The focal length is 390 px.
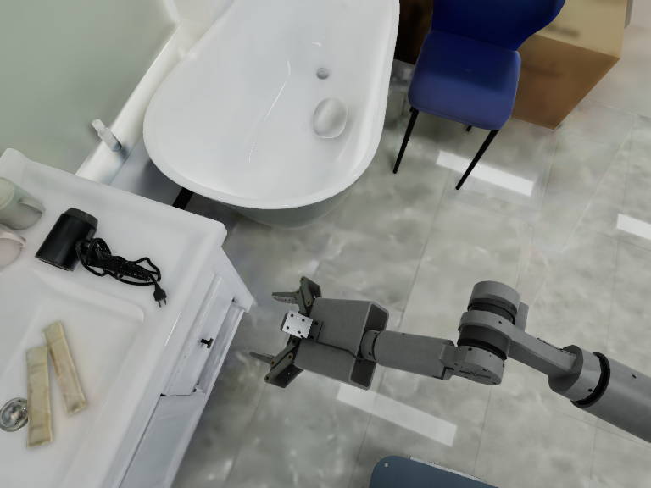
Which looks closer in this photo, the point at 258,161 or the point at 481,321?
the point at 481,321

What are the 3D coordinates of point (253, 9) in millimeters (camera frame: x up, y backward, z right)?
(908, -1522, -281)

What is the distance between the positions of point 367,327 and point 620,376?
0.24 metres

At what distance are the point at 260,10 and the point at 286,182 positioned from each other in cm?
68.6

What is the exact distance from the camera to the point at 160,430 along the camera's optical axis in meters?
0.97

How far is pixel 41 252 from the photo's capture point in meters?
0.77

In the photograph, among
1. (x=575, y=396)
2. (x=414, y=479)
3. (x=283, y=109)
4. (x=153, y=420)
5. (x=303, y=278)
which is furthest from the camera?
(x=283, y=109)

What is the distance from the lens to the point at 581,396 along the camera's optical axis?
0.36 meters

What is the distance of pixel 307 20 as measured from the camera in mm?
1776

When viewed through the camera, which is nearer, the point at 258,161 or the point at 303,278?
the point at 303,278

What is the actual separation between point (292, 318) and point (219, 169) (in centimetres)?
114.5

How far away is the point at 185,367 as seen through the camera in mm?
965

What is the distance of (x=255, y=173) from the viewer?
1.67 metres

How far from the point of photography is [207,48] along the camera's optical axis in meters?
1.33

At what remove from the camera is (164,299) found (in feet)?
2.64

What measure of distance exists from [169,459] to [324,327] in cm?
92.1

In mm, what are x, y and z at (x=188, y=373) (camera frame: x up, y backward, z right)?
(-331, -1006, -351)
